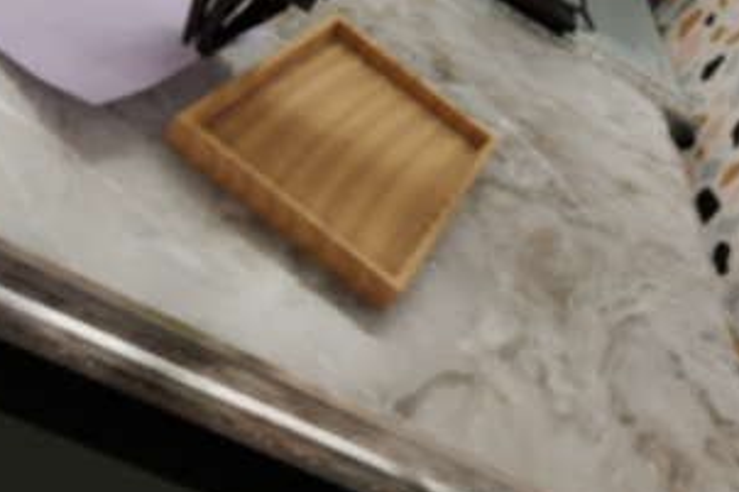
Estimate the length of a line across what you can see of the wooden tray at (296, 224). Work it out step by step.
Actual size ≈ 18.3 cm
Opposite edges: (179, 132), (393, 300)
Size in the image = √((393 − 179)² + (300 − 132)²) = 272 px
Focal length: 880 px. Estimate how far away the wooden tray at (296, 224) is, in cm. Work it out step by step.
Distance = focal length × actual size / size in the image = 880 × 18.3 / 272 = 59.2 cm
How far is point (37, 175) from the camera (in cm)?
52.2
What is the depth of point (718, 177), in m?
1.094
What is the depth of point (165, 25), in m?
0.664
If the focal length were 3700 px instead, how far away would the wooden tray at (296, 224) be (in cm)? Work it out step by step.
Distance = focal length × actual size / size in the image = 3700 × 18.3 / 272 = 248.9 cm
